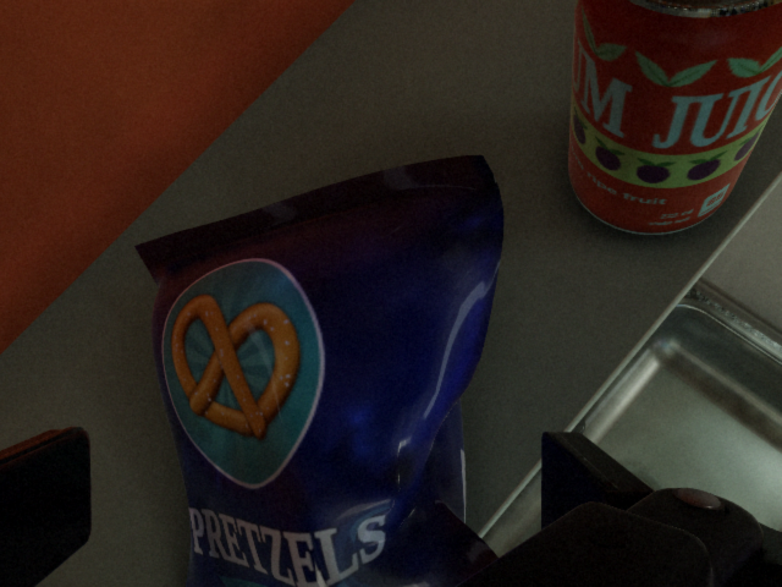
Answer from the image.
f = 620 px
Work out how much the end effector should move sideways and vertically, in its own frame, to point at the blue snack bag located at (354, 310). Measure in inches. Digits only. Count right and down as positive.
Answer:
[0.2, -1.2]
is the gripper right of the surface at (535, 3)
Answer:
No
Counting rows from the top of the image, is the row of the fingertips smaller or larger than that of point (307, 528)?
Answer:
Smaller
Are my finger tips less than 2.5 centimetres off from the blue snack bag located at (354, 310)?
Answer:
No
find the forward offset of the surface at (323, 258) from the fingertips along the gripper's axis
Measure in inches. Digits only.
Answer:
1.1
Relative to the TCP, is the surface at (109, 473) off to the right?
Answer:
No
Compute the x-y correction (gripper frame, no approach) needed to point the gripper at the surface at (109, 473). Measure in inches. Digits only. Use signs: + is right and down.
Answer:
[-3.7, 1.3]
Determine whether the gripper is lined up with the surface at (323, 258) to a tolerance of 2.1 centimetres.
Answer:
No
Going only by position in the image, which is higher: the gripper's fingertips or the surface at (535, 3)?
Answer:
The surface at (535, 3)
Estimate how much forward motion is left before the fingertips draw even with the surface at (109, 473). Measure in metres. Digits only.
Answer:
0.104
